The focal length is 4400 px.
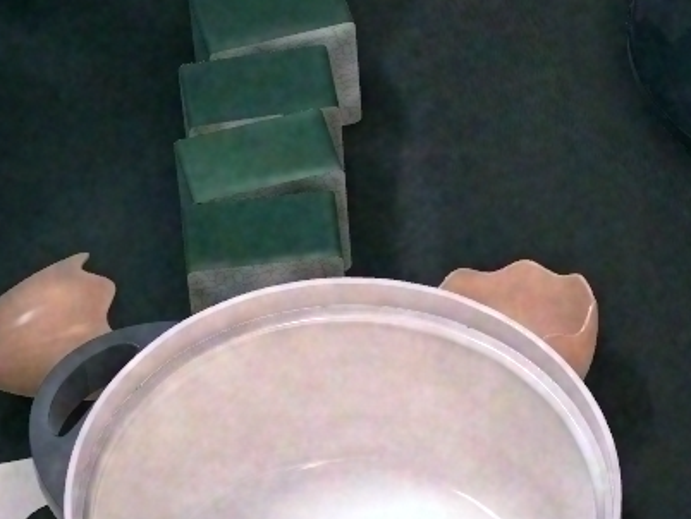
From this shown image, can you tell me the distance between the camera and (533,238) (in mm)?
1080

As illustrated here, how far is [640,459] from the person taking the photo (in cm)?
103.3

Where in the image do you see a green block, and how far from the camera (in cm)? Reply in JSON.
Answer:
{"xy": [289, 88], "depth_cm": 106.6}

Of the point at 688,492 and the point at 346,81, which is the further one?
the point at 346,81

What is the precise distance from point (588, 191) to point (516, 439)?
0.458 feet

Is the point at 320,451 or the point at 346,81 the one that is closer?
the point at 320,451

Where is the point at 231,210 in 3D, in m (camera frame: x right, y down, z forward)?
(-0.027, -0.012, 1.041)

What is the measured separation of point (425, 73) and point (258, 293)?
18.0 cm

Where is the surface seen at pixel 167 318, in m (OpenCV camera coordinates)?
(-0.043, 0.014, 1.069)

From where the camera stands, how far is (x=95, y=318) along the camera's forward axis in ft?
3.37

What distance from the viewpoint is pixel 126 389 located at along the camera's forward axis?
0.94 metres

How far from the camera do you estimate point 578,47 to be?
1.12m

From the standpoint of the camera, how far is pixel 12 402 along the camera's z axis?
1.05 metres

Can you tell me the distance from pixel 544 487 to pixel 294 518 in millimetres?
57

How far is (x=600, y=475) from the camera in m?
0.93

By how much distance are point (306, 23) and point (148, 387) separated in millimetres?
163

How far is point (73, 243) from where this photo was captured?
108.7 cm
